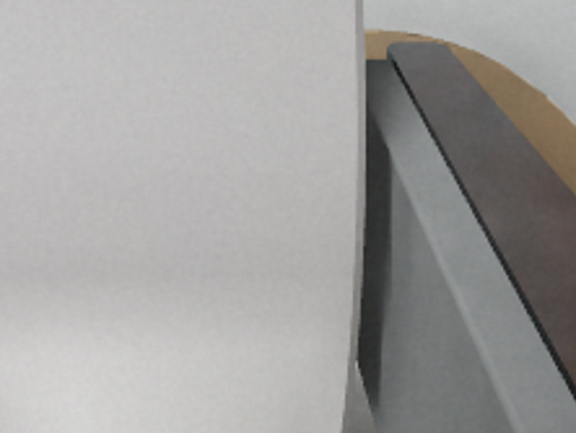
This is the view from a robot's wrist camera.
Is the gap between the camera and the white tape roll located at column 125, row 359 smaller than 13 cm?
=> yes
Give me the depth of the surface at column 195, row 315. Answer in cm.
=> about 6.7 cm
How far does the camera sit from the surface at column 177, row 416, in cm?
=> about 7.0 cm
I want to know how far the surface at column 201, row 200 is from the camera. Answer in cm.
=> about 6.5 cm
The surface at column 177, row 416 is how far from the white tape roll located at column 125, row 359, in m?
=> about 0.005 m
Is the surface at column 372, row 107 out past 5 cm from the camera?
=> yes
